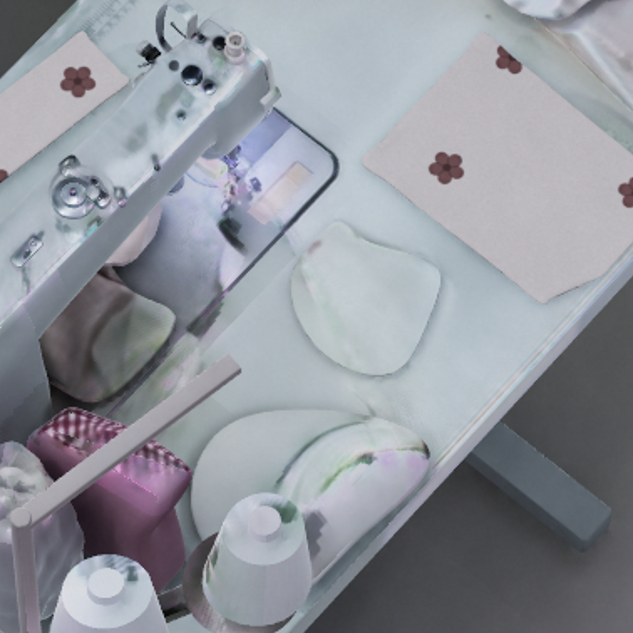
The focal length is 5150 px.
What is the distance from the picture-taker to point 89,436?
4173mm

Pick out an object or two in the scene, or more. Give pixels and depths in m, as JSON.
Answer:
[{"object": "white fabric scrap", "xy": [355, 278], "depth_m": 4.451}, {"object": "pink flower print fabric", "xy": [546, 206], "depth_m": 4.488}]

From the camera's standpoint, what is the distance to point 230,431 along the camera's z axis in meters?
4.385

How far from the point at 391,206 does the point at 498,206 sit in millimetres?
93

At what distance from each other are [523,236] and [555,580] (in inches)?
30.97

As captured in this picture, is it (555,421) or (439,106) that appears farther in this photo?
(555,421)

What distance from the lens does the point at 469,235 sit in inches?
176.24

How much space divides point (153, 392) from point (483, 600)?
85.0 centimetres

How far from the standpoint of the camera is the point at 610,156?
14.796 feet

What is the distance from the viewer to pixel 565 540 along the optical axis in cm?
520.1

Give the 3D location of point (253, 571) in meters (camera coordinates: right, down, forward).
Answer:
(-0.048, 0.196, 3.967)

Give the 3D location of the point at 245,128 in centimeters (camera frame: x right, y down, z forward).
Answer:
(-6.0, -15.9, 435.4)

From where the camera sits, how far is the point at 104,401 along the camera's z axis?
4.411m

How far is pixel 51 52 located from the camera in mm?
4540

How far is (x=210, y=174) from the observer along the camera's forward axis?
4.491 m

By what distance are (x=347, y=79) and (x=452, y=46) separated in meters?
0.099

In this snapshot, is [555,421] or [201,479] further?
[555,421]
